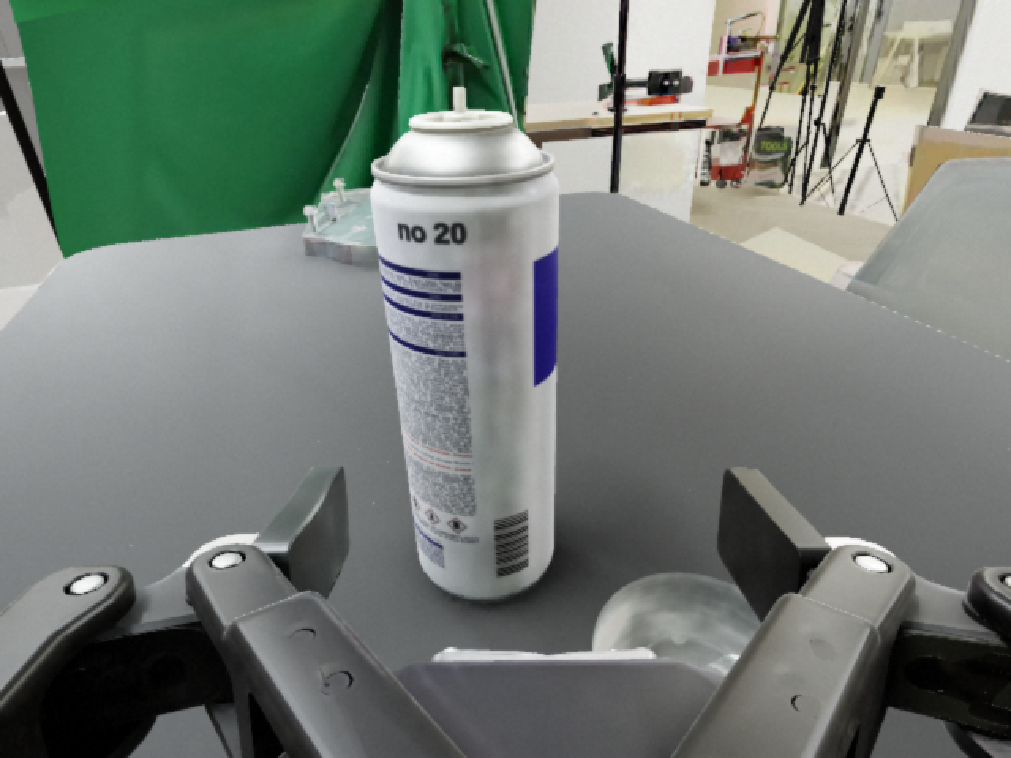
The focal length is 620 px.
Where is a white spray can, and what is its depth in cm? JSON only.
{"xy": [479, 269], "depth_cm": 18.0}
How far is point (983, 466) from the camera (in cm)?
31.9
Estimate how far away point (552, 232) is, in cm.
19.1
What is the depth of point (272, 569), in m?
0.093
